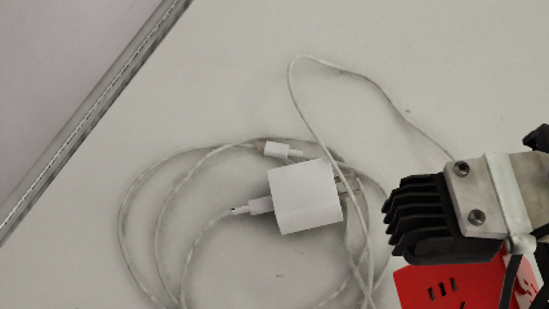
How wide must the gripper open to fit around the white plug @ (x=295, y=192)?
(A) 4cm
(B) 3cm
(C) 6cm
(A) 4cm
What distance is there between the long white cable @ (x=355, y=271) and the white plug @ (x=295, y=192)?
(A) 4cm
(B) 2cm
(C) 6cm
(C) 6cm
